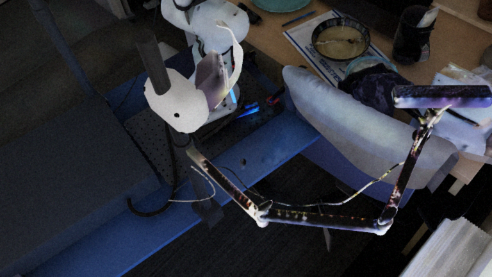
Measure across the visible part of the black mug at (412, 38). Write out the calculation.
True size ≈ 19.6 cm
Endpoints: (408, 65), (419, 5)
Size in pixels = √((419 - 408)² + (65 - 5)²) = 61 px
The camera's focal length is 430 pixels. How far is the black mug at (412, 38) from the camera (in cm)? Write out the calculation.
Distance = focal length × true size / size in pixels = 430 × 19.6 / 61 = 138.2 cm
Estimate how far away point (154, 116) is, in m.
1.447
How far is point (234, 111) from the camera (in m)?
1.369
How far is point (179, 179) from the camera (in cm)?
131.4
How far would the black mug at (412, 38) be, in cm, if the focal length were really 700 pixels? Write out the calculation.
Distance = focal length × true size / size in pixels = 700 × 19.6 / 61 = 224.9 cm
